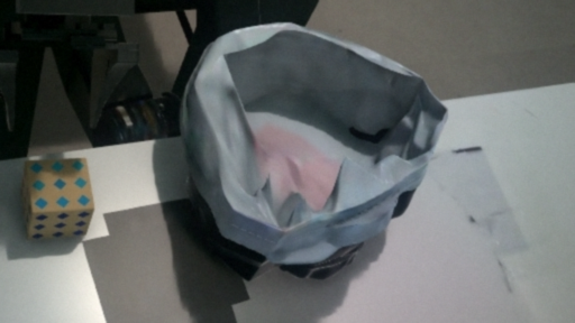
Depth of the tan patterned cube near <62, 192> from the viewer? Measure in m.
0.791m
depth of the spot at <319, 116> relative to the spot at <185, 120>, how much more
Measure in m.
0.162m
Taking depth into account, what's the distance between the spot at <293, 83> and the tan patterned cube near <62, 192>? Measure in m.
0.344m
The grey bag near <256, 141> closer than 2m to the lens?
Yes
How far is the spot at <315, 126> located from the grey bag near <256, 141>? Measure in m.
0.111m
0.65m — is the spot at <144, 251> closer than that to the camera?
No
